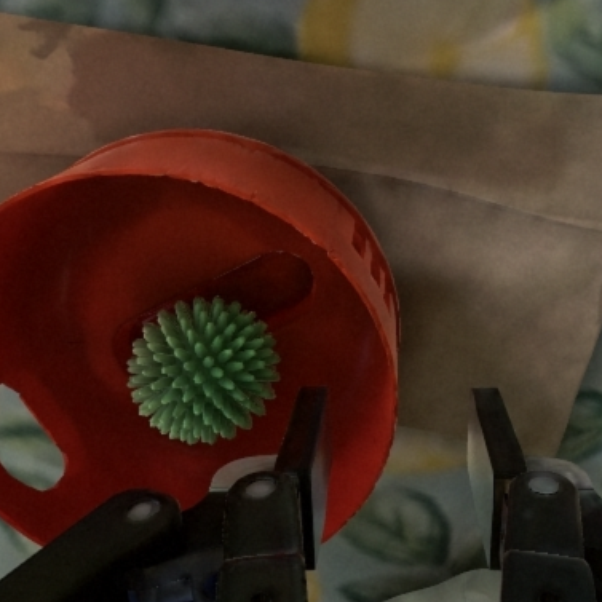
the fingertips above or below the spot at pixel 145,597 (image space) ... above
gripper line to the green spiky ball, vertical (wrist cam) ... up by 0.7 centimeters
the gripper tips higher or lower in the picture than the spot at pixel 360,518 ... higher
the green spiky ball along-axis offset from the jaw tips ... 3.0 centimeters
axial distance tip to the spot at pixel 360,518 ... 8.2 centimeters
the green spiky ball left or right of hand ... left
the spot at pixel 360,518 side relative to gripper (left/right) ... left
